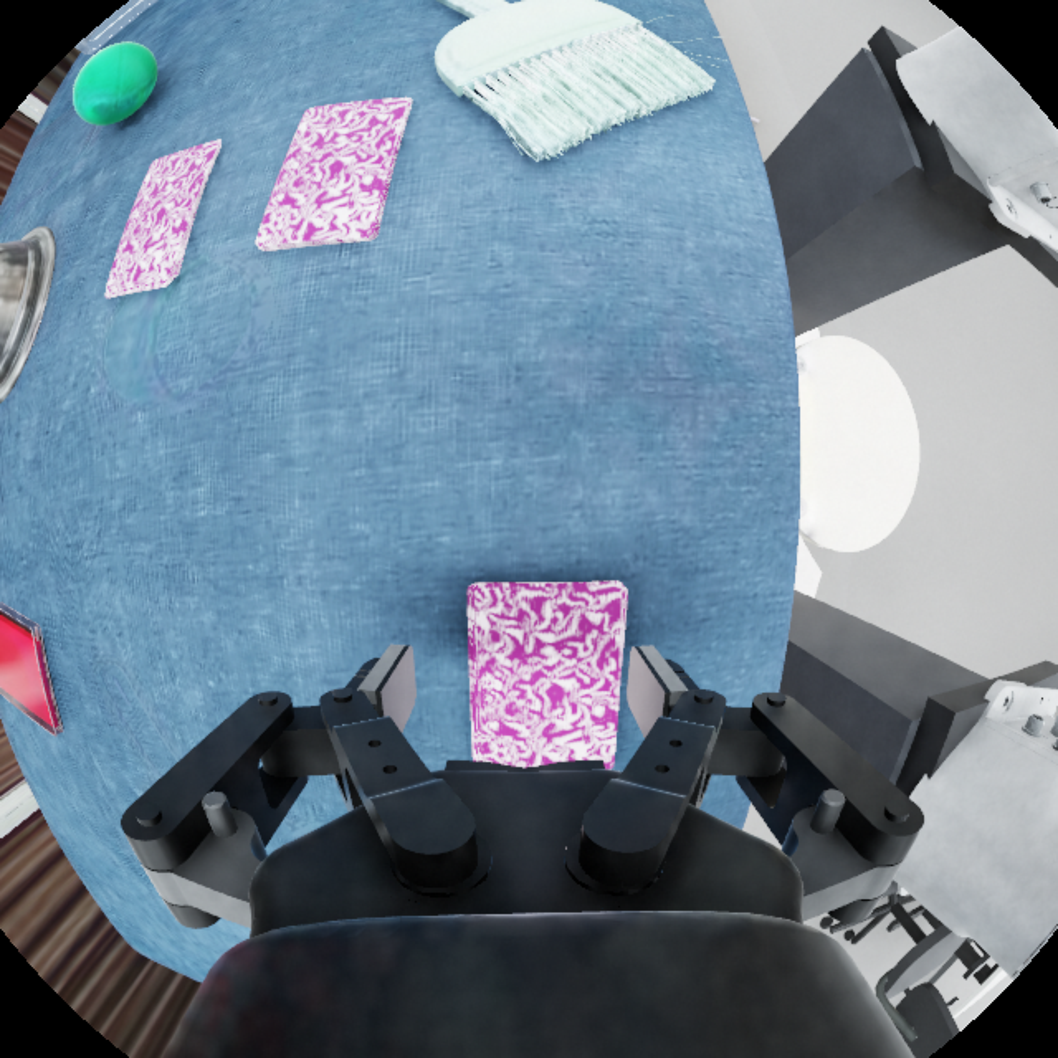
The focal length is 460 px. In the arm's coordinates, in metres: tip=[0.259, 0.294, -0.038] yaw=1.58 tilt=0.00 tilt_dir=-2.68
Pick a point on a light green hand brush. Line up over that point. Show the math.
Light green hand brush: pixel (586, 93)
Spot straight below the gripper: (521, 648)
Gap right in the image ~ 0.027 m
Gap up in the image ~ 0.250 m
Image right, in the arm's axes = (cos(yaw), sin(yaw)) = (cos(1.58), sin(1.58)) = (-0.009, 1.000)
Image up, in the arm's axes = (-sin(yaw), cos(yaw)) = (-1.000, -0.009)
Move = gap right * image right + gap up * image up = 0.027 * (-0.009, 1.000) + 0.250 * (-1.000, -0.009) = (-0.250, 0.025) m
Goal = tip + move = (0.259, 0.294) + (-0.250, 0.025) = (0.009, 0.319) m
Length of the move = sqrt((-0.250)**2 + 0.025**2) = 0.251 m
Lined up to begin with (within 0.02 m)? 0.251 >= 0.02, so no
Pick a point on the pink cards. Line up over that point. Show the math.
Pink cards: pixel (346, 199)
Spot straight below the gripper: (521, 648)
Gap right in the image ~ -0.077 m
Gap up in the image ~ 0.188 m
Image right, in the arm's axes = (cos(yaw), sin(yaw)) = (cos(1.58), sin(1.58)) = (-0.009, 1.000)
Image up, in the arm's axes = (-sin(yaw), cos(yaw)) = (-1.000, -0.009)
Move = gap right * image right + gap up * image up = -0.077 * (-0.009, 1.000) + 0.188 * (-1.000, -0.009) = (-0.187, -0.079) m
Goal = tip + move = (0.259, 0.294) + (-0.187, -0.079) = (0.072, 0.215) m
Length of the move = sqrt((-0.187)**2 + (-0.079)**2) = 0.203 m
Lined up to begin with (within 0.02 m)? 0.203 >= 0.02, so no
